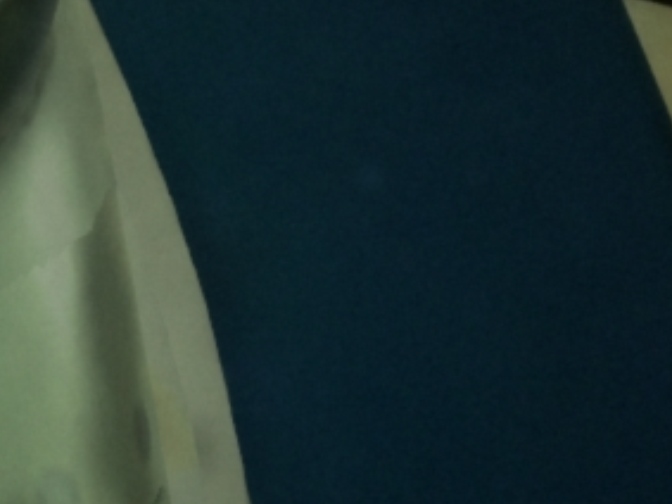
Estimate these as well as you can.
Distance from pixel (245, 355) to pixel (533, 412) (centimeters)? Number only. 3.1
Distance from pixel (58, 184) to pixel (440, 443) (centimeters)? Number only. 12.9
Distance from pixel (141, 391) to pixel (440, 279) (centimeters)? Number only. 13.0
Depth of pixel (440, 279) from the viewer (centimeters)? Number only. 23.5
Say the depth of pixel (440, 443). [centimeters] Number only. 22.3
What's the camera-distance offset of pixel (245, 355) beyond pixel (58, 184) (centimeters)? Number only. 12.4
